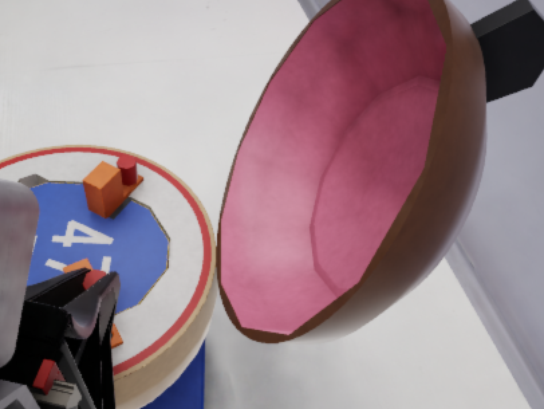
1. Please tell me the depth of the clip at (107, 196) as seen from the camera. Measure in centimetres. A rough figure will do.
The camera is 34 cm from the clip at (107, 196).
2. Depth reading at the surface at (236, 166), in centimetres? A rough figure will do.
That's 36 cm.
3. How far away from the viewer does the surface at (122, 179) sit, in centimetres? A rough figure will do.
About 36 cm.
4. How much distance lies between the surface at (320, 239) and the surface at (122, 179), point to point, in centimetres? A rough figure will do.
About 13 cm, straight-line.
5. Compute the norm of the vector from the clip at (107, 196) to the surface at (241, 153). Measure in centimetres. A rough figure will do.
I get 9 cm.
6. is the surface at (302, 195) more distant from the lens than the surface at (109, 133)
nope
